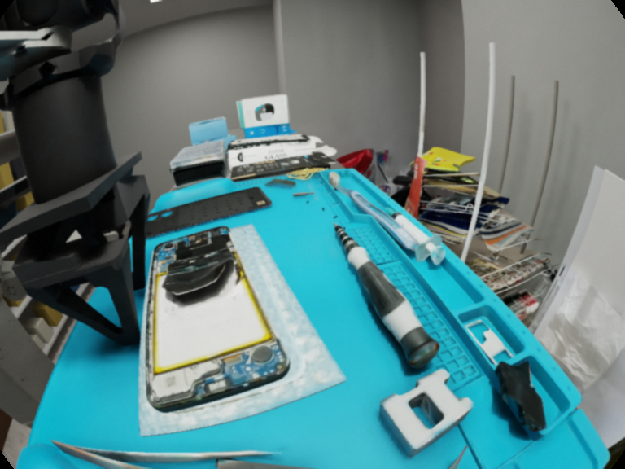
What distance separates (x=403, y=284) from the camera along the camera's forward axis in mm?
176

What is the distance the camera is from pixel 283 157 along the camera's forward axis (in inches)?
19.65

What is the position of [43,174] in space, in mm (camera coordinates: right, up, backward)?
(-127, 28, -74)

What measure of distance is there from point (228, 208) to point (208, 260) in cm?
13.0

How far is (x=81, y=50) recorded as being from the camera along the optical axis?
0.07m

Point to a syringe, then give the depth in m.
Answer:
[433, 244], 0.190 m

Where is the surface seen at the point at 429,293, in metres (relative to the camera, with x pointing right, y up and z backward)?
(0.079, -0.040, -0.161)

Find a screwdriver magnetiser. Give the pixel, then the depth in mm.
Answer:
(448, 409), 81 mm

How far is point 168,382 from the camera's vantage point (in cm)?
10.1

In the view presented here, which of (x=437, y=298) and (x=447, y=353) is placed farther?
(x=437, y=298)

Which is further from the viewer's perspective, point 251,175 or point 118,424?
point 251,175

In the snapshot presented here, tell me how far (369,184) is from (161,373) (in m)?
0.31

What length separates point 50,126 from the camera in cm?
6.8

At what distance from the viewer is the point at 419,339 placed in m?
0.11

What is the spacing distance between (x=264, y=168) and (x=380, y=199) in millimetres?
226

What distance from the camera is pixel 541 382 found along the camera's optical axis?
0.09 m

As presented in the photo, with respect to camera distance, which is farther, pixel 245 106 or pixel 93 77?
pixel 245 106

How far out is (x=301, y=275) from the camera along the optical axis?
0.632ft

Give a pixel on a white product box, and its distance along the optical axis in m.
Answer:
(277, 113), 0.606 m

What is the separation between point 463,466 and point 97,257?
185 millimetres
